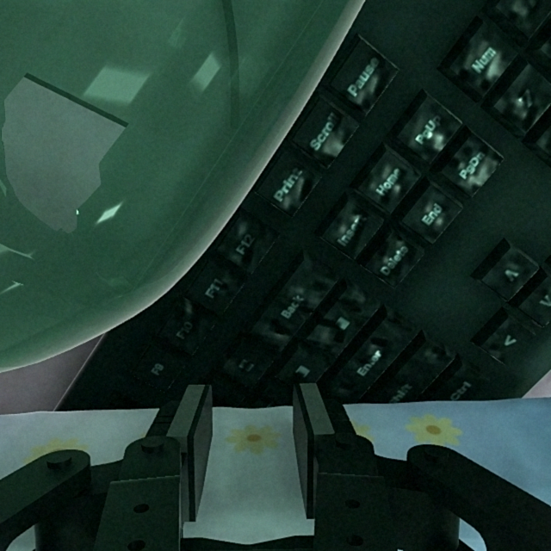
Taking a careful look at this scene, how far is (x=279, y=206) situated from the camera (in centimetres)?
16.3

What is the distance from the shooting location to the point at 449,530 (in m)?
0.104

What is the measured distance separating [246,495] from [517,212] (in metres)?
0.127

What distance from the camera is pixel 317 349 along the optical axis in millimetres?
191

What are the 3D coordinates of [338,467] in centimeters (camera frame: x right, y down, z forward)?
(1.3, 3.9, 10.3)

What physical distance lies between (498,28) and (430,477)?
12.9cm

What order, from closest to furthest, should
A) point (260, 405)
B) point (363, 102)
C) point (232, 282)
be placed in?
point (363, 102) < point (232, 282) < point (260, 405)

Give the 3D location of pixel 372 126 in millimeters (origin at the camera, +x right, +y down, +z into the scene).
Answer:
(31, -47, 160)

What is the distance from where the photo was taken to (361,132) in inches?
6.30

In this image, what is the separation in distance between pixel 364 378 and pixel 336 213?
6.6 cm

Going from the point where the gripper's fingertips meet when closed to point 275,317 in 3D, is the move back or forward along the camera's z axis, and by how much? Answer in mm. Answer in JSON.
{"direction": "forward", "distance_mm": 28}

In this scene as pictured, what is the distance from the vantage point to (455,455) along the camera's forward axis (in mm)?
109

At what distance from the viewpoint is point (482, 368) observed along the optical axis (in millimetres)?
198

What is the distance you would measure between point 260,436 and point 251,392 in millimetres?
39

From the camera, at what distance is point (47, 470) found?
102 mm

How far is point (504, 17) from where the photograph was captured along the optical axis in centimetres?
14.5

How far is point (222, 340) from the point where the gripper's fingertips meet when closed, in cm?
4.4

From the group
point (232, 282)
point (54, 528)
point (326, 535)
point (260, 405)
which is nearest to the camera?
point (326, 535)

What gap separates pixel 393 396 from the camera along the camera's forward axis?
0.195m

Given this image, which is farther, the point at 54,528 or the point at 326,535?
the point at 54,528

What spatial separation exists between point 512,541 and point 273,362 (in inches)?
4.57

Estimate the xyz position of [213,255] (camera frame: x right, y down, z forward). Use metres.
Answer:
(-0.022, -0.007, 0.174)

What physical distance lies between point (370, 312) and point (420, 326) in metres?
0.023

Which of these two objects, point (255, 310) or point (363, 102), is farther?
point (255, 310)

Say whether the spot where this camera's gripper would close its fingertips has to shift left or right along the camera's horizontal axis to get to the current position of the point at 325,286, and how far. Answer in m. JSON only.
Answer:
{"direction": "right", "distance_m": 0.024}

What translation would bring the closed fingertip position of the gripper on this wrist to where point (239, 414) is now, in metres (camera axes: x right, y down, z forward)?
(-0.005, 0.003, 0.022)
